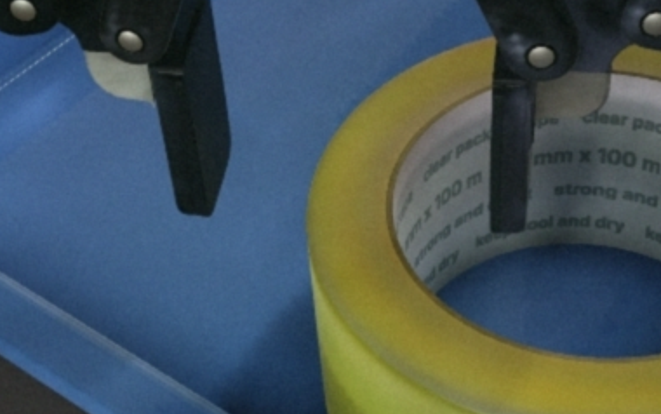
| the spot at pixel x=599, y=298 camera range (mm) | 322 |
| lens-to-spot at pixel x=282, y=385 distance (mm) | 310 |
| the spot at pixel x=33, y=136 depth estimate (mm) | 376 |
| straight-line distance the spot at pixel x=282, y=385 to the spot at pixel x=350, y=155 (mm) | 57 |
